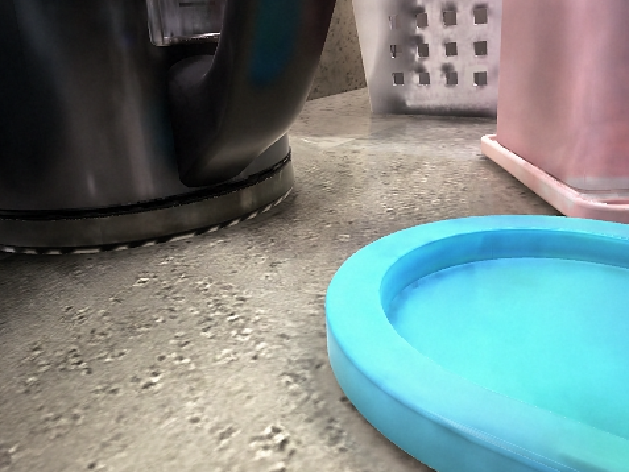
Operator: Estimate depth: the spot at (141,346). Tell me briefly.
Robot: Along the camera's viewing axis, the spot at (141,346) is 145 millimeters out.
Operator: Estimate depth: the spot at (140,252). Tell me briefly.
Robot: In camera coordinates, the spot at (140,252) has a depth of 207 millimeters.
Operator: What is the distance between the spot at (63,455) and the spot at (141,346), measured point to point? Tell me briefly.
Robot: The estimated distance from the spot at (141,346) to the spot at (63,455) is 39 millimeters.
